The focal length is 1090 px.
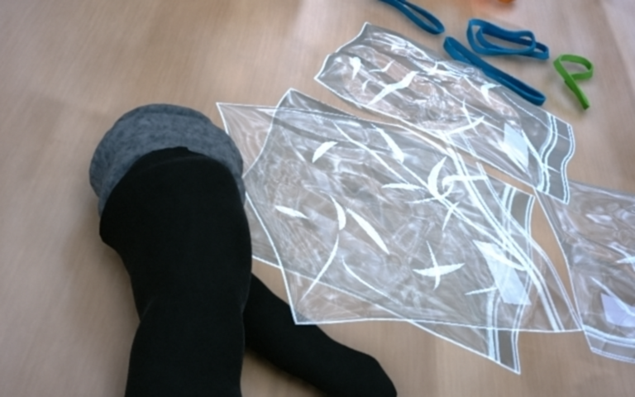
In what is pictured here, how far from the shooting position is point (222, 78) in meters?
0.614

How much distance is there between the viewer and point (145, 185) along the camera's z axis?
435mm

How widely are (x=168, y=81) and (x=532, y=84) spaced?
0.930 feet

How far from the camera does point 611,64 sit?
32.90 inches

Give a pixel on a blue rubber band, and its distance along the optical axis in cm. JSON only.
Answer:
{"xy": [422, 24], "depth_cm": 76.0}

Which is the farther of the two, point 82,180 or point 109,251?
point 82,180

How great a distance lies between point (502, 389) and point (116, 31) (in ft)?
0.962

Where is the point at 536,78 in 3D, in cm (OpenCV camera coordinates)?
(15.4, -8.5, 76.7)

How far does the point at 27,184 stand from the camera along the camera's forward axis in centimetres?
48.4

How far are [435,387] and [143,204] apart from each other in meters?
0.150

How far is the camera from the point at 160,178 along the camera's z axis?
0.435 m

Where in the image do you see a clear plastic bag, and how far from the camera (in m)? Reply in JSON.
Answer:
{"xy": [347, 231], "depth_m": 0.498}

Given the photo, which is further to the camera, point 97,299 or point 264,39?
point 264,39

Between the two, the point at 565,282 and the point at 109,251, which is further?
the point at 565,282

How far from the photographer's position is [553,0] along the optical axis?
0.901m

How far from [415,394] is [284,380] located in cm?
6.0

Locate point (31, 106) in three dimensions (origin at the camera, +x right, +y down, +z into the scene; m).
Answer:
(-0.139, -0.045, 0.530)

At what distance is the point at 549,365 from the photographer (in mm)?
515

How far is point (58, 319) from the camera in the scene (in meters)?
0.427
